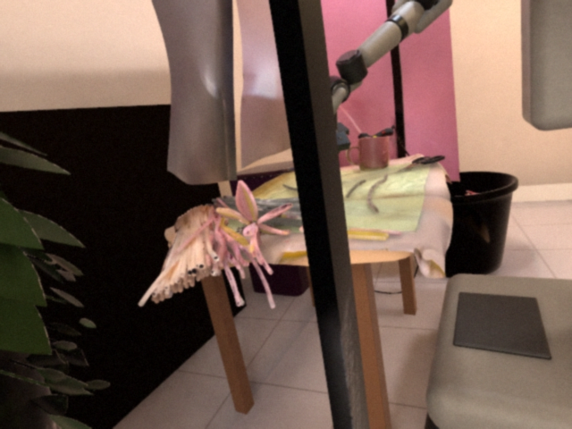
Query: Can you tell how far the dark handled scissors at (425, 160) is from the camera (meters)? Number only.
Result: 0.94
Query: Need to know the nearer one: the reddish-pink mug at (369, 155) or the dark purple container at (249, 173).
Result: reddish-pink mug
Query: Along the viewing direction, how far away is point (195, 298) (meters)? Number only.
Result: 1.12
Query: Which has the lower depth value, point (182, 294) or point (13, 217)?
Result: point (13, 217)
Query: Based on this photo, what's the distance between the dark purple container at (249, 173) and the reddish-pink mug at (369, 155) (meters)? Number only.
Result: 0.48
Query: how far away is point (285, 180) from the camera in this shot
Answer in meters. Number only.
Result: 1.06
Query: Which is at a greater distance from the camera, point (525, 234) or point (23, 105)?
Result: point (525, 234)
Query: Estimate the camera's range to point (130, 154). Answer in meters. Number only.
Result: 0.93
